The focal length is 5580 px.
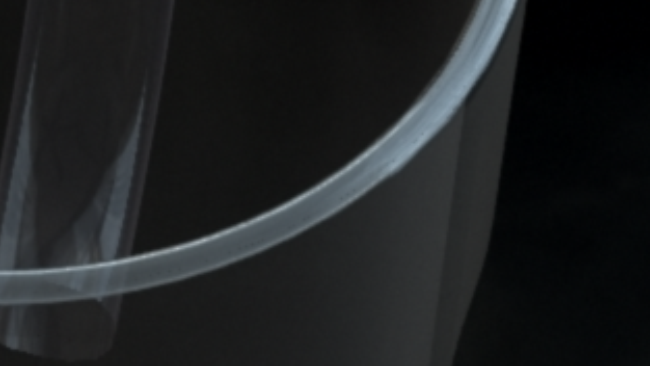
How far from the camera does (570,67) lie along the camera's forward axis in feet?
2.137

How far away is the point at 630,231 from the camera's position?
637 millimetres

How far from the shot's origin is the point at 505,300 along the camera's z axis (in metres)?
0.629

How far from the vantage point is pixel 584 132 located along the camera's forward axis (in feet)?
2.118

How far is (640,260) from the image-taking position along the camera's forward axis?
63.4 centimetres

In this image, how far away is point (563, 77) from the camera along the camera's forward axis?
0.650m
